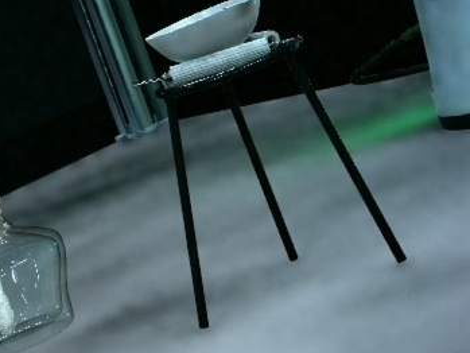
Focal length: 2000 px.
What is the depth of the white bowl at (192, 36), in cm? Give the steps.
True span ≈ 5.7 cm
Opposite edges: (157, 50), (258, 13)
Span in the image = √((258 − 157)² + (50 − 13)²) = 108 px
Depth = focal length × true span ÷ span in the image = 2000 × 5.7 ÷ 108 = 105.6 cm
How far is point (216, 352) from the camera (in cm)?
101.8
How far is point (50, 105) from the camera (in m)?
1.992
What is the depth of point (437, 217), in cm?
113.1
